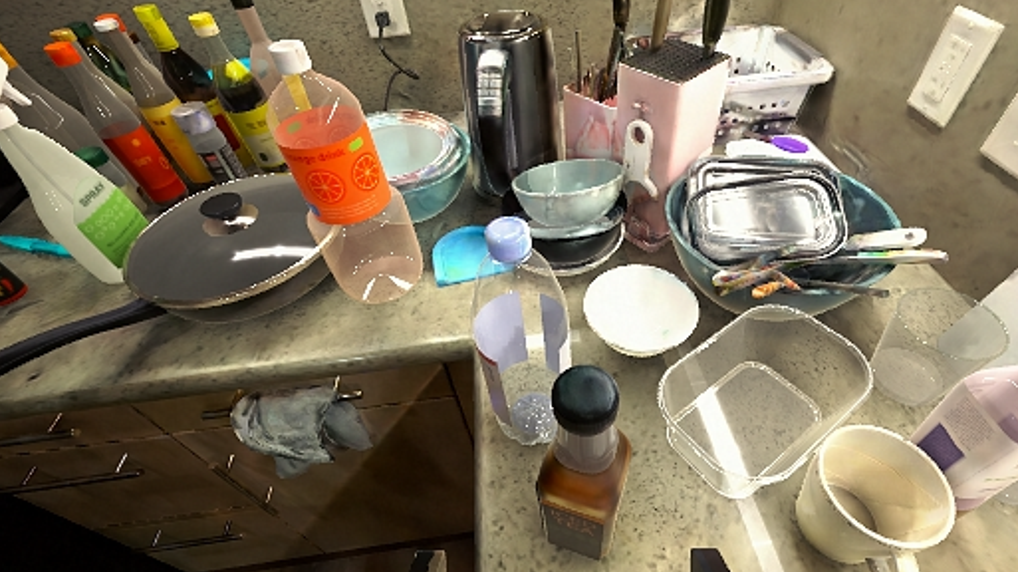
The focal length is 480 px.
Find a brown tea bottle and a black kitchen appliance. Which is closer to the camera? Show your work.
Brown tea bottle: pixel (598, 469), depth ≈ 31.2 cm
Black kitchen appliance: pixel (505, 143), depth ≈ 62.2 cm
Compare the depths: 31.2 < 62.2
Closer to the camera: brown tea bottle
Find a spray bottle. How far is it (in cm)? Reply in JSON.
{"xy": [70, 189], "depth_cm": 60.6}
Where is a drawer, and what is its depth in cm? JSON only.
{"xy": [76, 479], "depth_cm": 70.1}
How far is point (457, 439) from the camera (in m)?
0.83
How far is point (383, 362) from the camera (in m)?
0.58
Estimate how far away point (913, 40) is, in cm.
62.5
